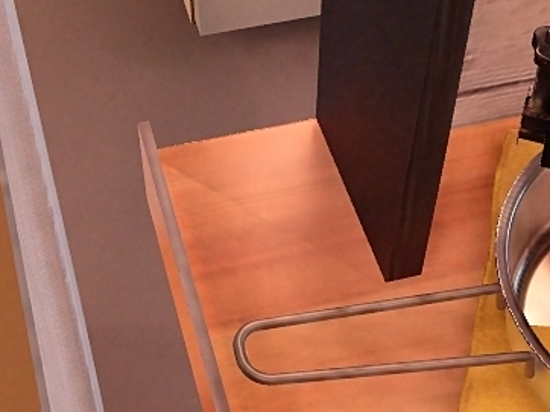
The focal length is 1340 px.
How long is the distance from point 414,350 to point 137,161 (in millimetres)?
742

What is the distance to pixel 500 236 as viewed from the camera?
30.8 cm

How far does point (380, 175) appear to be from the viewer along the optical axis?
1.082 feet

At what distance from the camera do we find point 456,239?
351 mm

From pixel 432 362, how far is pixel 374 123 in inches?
2.64

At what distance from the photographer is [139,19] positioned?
3.796ft

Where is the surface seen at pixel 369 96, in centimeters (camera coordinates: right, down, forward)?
(2.3, -2.7, 32.6)

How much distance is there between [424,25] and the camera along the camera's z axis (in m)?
0.280

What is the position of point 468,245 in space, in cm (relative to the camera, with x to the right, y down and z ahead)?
(5.1, 1.0, 35.0)

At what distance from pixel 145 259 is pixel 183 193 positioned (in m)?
0.638

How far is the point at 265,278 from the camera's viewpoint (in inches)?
13.51

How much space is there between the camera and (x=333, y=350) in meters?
0.329

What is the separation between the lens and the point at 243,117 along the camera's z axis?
108.4 centimetres

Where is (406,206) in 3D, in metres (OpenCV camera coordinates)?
(0.031, 0.000, 0.320)

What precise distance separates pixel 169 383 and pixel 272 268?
0.594m

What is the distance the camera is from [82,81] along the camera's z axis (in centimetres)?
111.0

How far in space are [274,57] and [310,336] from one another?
811 millimetres
